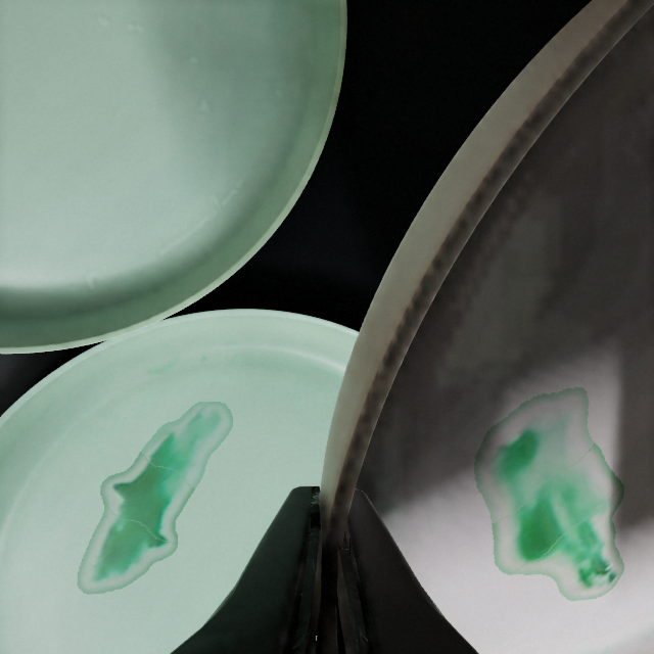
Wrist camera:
Query: the depth at the surface at (451, 201) (m)?
Result: 0.065 metres
Query: Is the surface at (363, 456) more remote from the camera than the surface at (476, 353)?
Result: no
Query: Which sits closer to the camera, the surface at (236, 161) or the surface at (627, 368), in this frame?
Result: the surface at (627, 368)
Query: Depth reading at the surface at (78, 166) (m)?
Result: 0.183 metres
